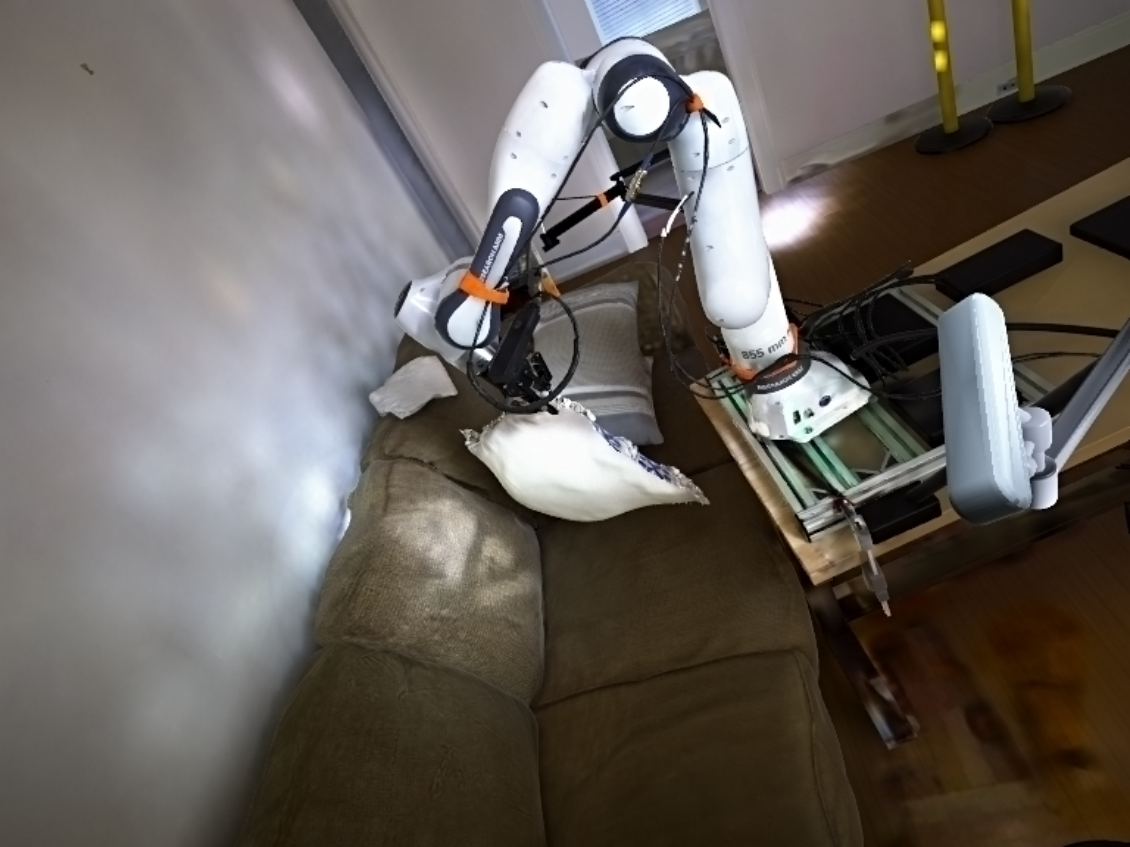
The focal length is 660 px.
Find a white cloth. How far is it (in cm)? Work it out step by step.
Location: (396, 396)
Edges: (373, 404), (445, 372)
Apparent span = sqrt((445 - 373)^2 + (404 - 372)^2) = 79 px
Actual span: about 22.9 cm
Depth = focal length * actual span / apparent span = 660 * 22.9 / 79 = 191.3 cm
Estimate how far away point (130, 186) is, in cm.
145.3
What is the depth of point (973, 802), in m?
1.34
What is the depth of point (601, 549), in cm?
166.5
